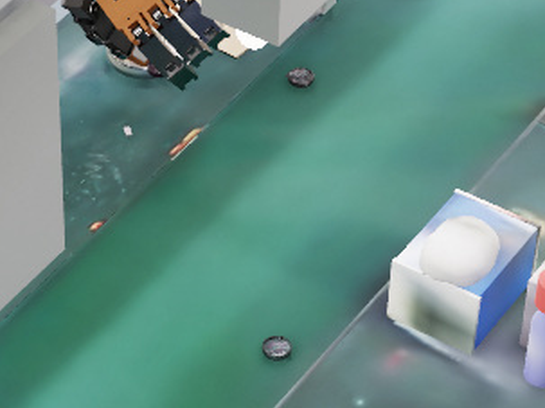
Operator: how far is it the point at <126, 49> to the point at <367, 367>
I need it in feet. Roughly is fine.
Robot: ~2 feet
Operator: distance the point at <452, 38> and the point at <434, 230>
I need it in feet. Roughly is fine.
Robot: ~2 feet
Operator: I want to know how far the point at <144, 295> is from the point at <191, 128>. I need it in feet. Roughly is fine.
Robot: ~1 foot
